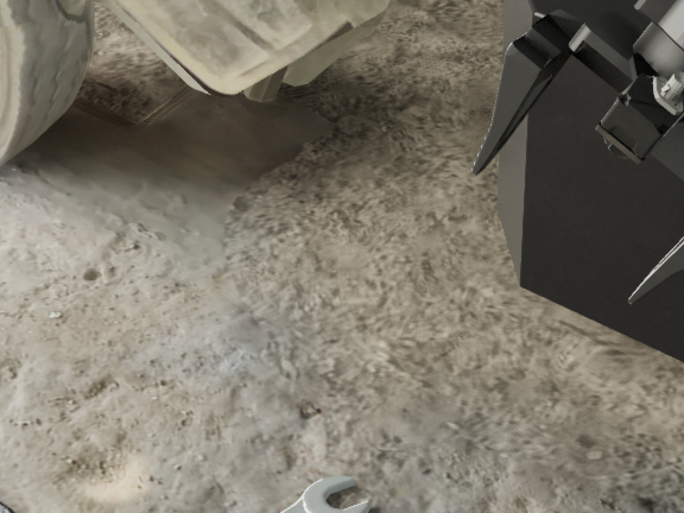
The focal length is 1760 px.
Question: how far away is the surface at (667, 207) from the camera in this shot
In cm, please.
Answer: 103.7

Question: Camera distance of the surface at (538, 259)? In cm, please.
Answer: 113.2

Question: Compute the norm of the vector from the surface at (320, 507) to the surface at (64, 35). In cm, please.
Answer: 39.3

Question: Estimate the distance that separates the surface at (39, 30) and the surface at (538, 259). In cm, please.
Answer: 37.1

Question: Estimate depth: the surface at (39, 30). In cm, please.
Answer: 119.5

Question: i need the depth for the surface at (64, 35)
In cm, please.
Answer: 122.3

